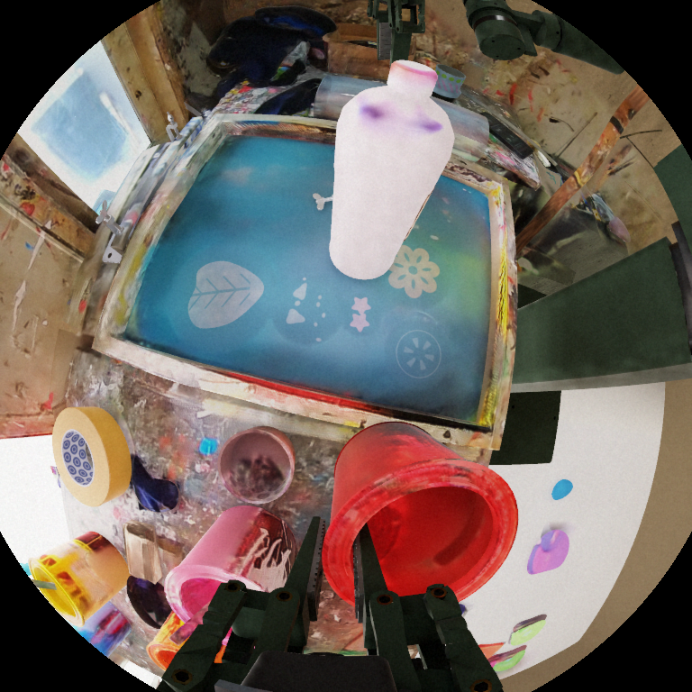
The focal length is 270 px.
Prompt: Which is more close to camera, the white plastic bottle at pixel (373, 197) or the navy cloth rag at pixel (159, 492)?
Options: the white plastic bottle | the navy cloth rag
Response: the white plastic bottle

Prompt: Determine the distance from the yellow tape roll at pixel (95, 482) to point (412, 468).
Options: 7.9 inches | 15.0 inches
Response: 15.0 inches

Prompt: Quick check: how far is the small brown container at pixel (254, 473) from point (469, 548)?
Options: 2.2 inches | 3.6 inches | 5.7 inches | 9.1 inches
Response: 9.1 inches

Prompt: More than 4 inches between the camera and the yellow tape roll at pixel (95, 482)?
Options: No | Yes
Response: Yes

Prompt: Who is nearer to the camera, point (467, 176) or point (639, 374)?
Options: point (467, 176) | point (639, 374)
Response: point (639, 374)

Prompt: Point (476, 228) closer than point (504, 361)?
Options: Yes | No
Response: No

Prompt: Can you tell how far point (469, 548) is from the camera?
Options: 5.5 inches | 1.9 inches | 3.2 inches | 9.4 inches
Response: 5.5 inches

